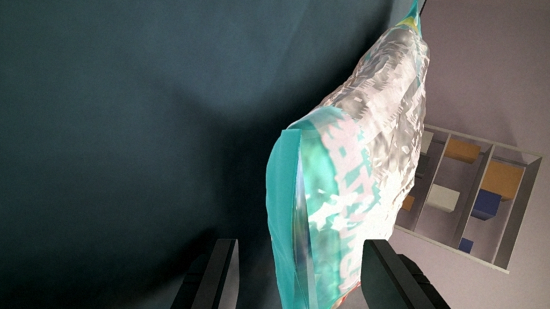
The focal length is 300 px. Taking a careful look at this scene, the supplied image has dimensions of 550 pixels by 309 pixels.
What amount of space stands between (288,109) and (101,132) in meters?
0.090

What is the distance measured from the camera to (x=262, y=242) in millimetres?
169

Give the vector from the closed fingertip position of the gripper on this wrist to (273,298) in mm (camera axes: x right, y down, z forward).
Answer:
(-11, 66, 116)

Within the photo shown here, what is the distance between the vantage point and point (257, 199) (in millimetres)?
145

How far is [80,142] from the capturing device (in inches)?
2.50

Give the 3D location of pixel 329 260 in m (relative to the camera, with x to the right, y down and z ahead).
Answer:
(0.023, 0.044, 0.124)

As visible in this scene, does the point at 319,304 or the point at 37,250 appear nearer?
the point at 37,250

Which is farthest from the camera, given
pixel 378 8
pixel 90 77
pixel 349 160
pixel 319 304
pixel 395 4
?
pixel 395 4

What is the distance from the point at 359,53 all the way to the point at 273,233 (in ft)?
0.509

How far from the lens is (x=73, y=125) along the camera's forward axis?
0.201 ft

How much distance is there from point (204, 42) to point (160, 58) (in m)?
0.016

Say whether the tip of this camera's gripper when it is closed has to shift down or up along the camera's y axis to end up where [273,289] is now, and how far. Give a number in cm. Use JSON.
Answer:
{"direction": "down", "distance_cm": 5.8}

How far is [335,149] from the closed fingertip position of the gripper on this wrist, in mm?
44

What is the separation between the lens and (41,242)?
63 mm

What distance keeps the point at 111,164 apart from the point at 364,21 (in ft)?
0.602

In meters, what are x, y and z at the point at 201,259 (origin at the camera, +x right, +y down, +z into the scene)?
(-0.024, 0.035, 0.098)

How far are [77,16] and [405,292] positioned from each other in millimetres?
97

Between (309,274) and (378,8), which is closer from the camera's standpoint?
(309,274)

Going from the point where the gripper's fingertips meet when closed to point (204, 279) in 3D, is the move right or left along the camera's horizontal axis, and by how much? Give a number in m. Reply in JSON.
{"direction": "left", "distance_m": 0.029}

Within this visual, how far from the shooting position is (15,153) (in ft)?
0.178

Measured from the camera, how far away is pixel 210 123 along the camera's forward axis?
97 mm

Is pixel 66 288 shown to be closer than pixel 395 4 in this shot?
Yes

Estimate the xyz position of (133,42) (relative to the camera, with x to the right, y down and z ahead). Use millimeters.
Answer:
(-32, -25, 66)

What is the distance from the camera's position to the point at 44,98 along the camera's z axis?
0.055m

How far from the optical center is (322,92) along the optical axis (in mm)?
174

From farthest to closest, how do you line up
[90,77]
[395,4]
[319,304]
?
[395,4], [319,304], [90,77]
